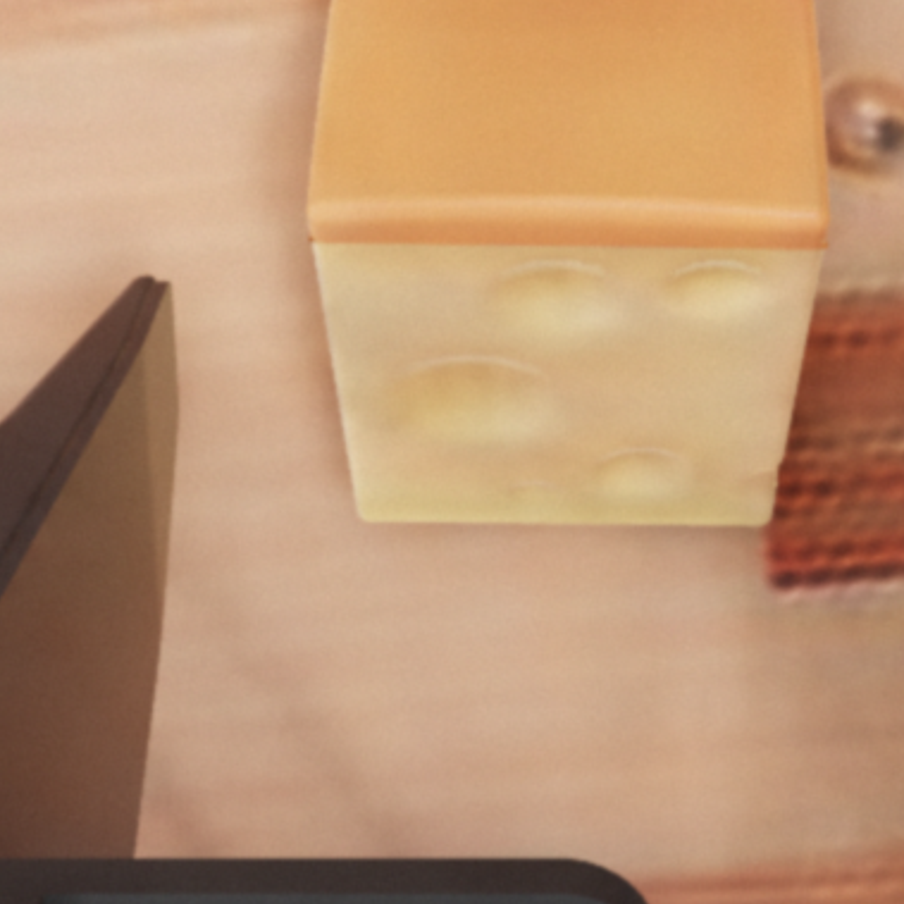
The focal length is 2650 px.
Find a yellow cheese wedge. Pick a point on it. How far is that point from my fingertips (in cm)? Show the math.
Where the fingertips would meet: pixel (596, 349), depth ≈ 20.6 cm
Yellow cheese wedge: pixel (654, 144), depth ≈ 19.4 cm
Ahead = object depth − fingertip depth = 19.4 − 20.6 = -1.2 cm
Right of the fingertips ≈ 0.4 cm
Down from the fingertips ≈ -1.6 cm
Straight-line distance = √(ahead² + right² + down²) = √((-1.2)² + 0.4² + (-1.6)²) = 2.0 cm
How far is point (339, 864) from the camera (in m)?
0.128
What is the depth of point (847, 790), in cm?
25.6
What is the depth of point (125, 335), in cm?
19.1
